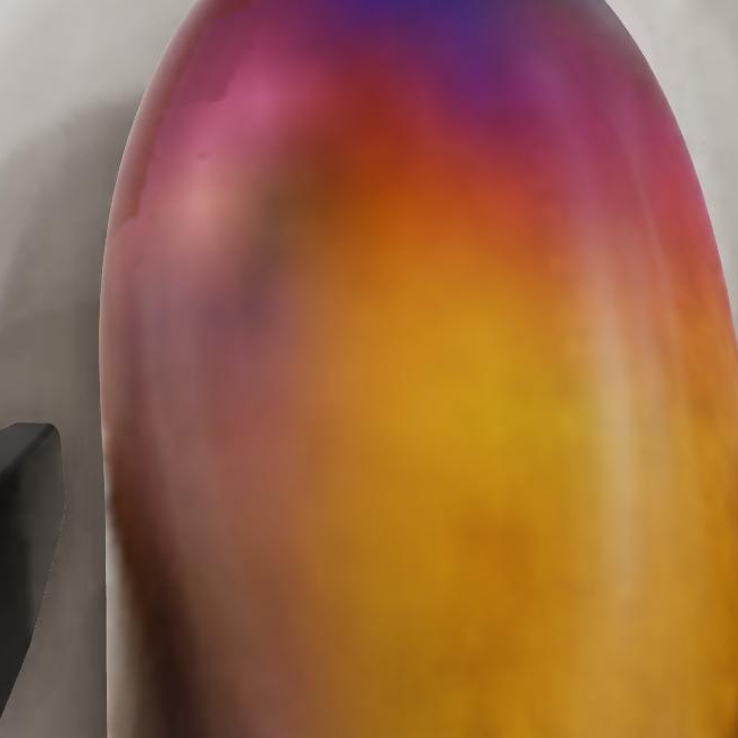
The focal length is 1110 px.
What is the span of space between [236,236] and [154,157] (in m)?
0.013

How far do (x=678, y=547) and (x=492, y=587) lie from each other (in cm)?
1.5

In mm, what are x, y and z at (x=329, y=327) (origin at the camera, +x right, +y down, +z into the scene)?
(-3, -3, 89)

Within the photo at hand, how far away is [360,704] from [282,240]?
0.122 feet

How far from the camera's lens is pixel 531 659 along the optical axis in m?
0.081

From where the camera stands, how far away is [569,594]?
8.3 centimetres

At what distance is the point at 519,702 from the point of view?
3.16 inches

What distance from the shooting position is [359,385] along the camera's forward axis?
3.46 inches

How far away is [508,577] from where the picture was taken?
8.3 centimetres

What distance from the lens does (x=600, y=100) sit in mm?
99

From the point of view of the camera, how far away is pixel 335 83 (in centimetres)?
9.6

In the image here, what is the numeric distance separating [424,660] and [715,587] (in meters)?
0.024

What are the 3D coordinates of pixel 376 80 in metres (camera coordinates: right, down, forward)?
(0.001, -0.025, 0.096)

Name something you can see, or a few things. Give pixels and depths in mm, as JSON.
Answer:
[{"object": "mango", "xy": [361, 119], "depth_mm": 95}]

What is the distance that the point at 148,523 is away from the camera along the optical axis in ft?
0.295
